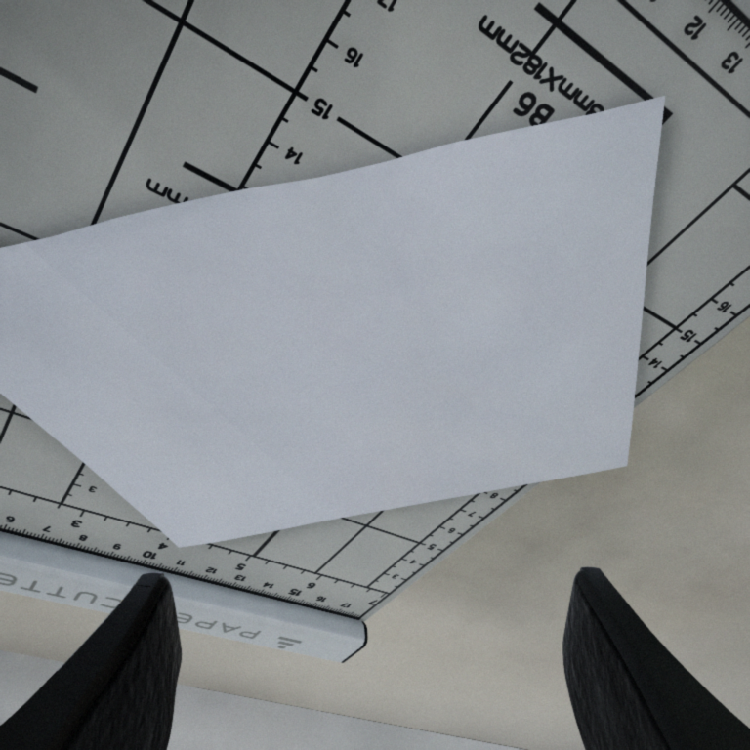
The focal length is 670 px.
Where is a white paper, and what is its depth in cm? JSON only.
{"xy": [413, 387], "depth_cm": 15.9}
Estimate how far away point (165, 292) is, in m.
0.135
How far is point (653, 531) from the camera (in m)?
0.281
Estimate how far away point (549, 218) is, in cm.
13.0
